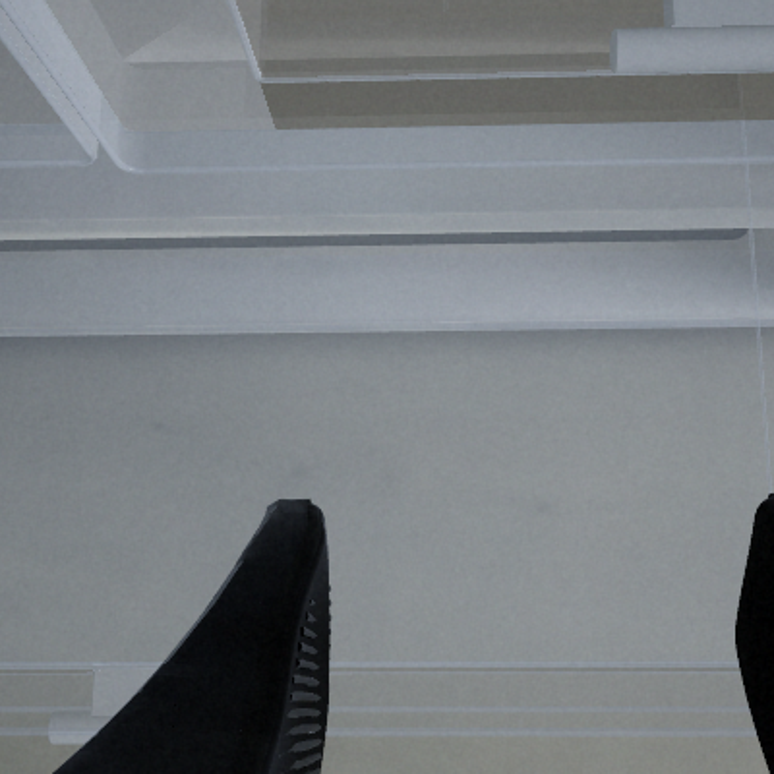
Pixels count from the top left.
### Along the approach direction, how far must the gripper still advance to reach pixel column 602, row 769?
0.101 m

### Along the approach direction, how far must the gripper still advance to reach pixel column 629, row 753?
0.104 m

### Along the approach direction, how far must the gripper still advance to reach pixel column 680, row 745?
0.105 m

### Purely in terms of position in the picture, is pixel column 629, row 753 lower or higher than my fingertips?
lower

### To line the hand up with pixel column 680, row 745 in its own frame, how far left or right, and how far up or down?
right 0.051 m / down 0.143 m

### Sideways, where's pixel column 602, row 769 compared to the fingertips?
right 0.032 m

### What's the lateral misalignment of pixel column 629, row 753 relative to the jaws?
right 0.038 m

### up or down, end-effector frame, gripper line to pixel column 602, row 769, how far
down 0.147 m

